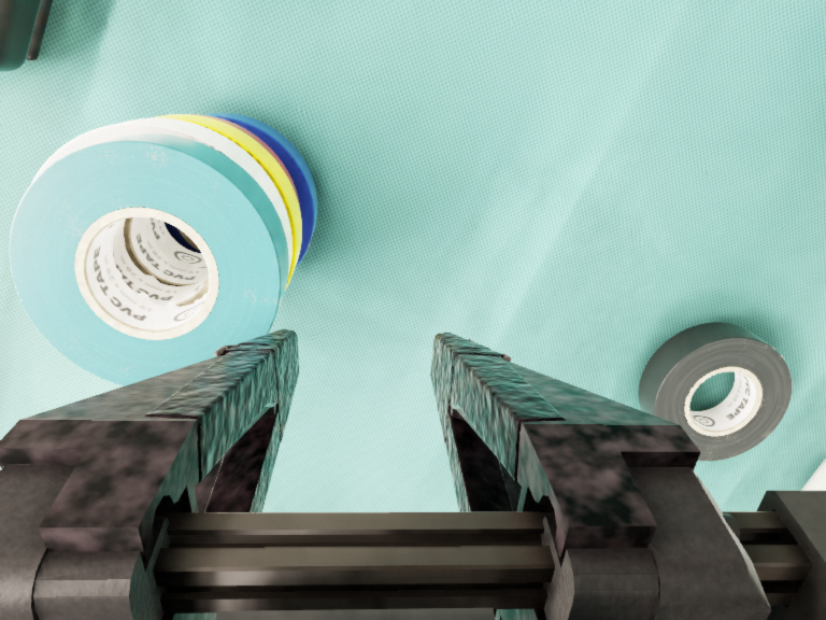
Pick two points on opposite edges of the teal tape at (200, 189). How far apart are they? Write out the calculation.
True span ≈ 7.2 cm
Edge pixels: (18, 294), (276, 211)
Apparent span = √((276 - 18)² + (294 - 211)²) = 271 px
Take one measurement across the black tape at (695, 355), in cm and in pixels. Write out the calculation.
True span ≈ 6.9 cm
Edge pixels: (665, 342), (770, 433)
Apparent span = √((770 - 665)² + (433 - 342)²) = 139 px
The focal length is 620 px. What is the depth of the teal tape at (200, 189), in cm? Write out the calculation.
Depth = focal length × true span / apparent span = 620 × 7.2 / 271 = 16.5 cm
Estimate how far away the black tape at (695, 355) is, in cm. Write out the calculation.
Depth = focal length × true span / apparent span = 620 × 6.9 / 139 = 30.8 cm
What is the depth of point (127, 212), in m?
0.160
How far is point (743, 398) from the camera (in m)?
0.304
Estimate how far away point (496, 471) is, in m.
0.141
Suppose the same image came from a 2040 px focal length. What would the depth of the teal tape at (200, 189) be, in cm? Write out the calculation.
Depth = focal length × true span / apparent span = 2040 × 7.2 / 271 = 54.2 cm
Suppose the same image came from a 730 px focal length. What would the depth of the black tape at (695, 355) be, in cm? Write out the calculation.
Depth = focal length × true span / apparent span = 730 × 6.9 / 139 = 36.2 cm
